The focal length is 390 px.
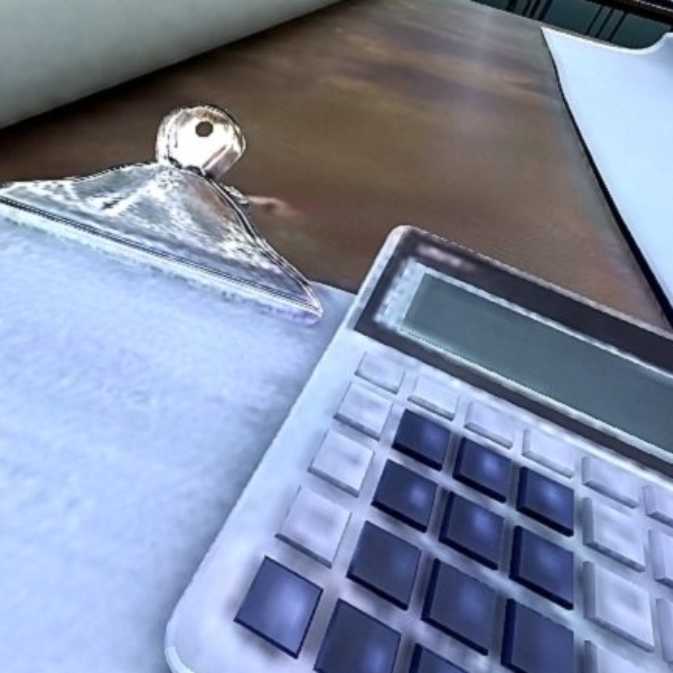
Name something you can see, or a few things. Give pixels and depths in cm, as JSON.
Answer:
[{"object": "long white roll", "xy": [19, 0], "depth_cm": 15.9}, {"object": "silver clip", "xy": [151, 216], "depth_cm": 15.4}]

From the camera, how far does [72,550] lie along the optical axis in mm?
92

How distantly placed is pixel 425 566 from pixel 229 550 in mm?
45

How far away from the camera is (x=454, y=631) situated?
0.08m

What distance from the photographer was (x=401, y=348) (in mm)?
129

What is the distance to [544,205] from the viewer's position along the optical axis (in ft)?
0.93

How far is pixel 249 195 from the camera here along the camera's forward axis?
212 mm

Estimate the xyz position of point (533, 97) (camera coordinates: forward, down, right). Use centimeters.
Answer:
(47.5, -28.9, 23.3)

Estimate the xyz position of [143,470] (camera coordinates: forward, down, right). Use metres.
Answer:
(0.107, 0.037, -0.055)

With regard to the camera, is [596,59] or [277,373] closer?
[277,373]

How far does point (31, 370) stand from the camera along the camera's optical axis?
0.386ft

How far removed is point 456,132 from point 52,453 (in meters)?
0.37

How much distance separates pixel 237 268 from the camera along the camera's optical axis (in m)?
0.15

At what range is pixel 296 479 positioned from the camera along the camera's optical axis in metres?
0.10

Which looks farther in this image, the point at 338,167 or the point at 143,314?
the point at 338,167

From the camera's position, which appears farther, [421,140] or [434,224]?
[421,140]

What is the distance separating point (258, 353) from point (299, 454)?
0.165ft
